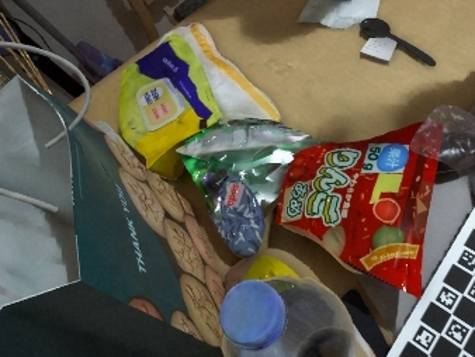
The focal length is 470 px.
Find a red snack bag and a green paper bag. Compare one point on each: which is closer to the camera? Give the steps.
Red snack bag: at (363, 198), depth ≈ 46.9 cm
Green paper bag: at (2, 264), depth ≈ 37.2 cm
Compare the depths: 37.2 < 46.9
Answer: green paper bag
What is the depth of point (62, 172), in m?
0.444
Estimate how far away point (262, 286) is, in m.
0.231
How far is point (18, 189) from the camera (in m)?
0.447
